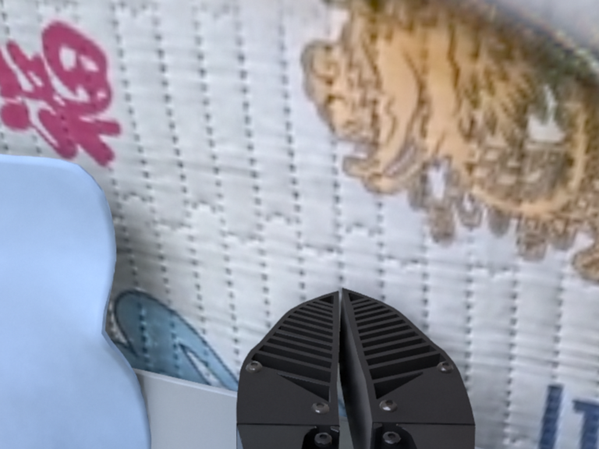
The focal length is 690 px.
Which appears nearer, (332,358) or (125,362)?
(332,358)

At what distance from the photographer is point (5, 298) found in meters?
0.22

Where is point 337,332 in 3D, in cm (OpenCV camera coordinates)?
(1.0, 2.8, 18.2)

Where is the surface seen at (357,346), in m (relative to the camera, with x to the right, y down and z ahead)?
(0.015, 0.031, 0.174)

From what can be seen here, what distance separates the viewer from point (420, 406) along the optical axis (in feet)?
0.50

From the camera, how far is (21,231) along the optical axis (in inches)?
8.32

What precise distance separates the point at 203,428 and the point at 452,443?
4.06 inches

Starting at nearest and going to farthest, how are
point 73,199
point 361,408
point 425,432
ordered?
point 425,432 → point 361,408 → point 73,199

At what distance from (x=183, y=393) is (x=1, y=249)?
2.87 inches

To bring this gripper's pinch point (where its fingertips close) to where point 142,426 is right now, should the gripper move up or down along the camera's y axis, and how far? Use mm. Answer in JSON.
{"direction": "down", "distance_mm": 34}

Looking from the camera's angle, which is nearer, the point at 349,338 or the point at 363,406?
the point at 363,406

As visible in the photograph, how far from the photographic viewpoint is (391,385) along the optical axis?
0.16 meters

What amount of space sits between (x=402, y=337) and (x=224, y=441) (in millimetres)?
76

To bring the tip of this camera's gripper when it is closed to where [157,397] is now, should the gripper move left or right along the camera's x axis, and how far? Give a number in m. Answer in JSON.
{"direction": "left", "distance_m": 0.057}

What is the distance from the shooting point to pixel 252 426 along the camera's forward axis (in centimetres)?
14.6

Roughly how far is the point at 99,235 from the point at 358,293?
3.05 inches

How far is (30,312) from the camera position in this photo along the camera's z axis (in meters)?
0.22

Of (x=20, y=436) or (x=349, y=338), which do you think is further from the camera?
(x=20, y=436)

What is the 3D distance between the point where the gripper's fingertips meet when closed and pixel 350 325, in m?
0.03

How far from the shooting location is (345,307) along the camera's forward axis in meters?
0.19

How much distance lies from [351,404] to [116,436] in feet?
0.30

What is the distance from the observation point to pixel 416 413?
0.492 ft

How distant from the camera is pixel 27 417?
23.1 cm

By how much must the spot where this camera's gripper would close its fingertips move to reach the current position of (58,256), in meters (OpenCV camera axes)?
(-0.084, -0.022, 0.000)

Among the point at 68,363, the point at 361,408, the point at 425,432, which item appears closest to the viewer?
the point at 425,432

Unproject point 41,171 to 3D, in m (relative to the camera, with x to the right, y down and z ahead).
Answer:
(-0.073, -0.015, 0.196)

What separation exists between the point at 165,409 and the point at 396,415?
0.10m
